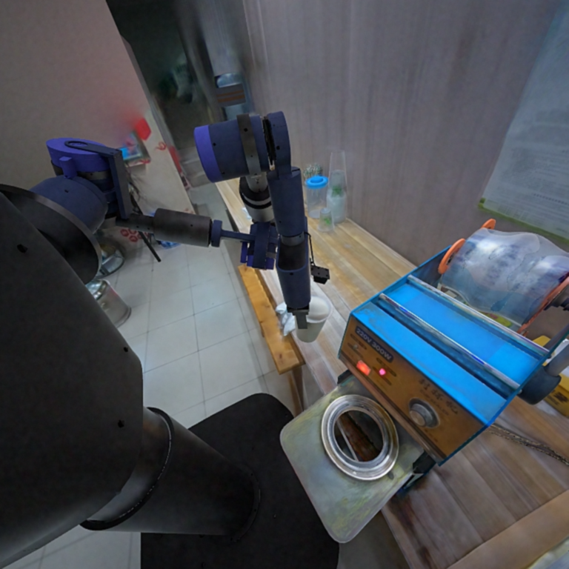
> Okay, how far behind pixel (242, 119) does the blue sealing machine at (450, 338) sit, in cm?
6.9
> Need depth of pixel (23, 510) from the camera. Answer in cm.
15.2
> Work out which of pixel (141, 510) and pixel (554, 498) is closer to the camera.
pixel (141, 510)
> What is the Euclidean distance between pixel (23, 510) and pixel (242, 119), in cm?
36.2
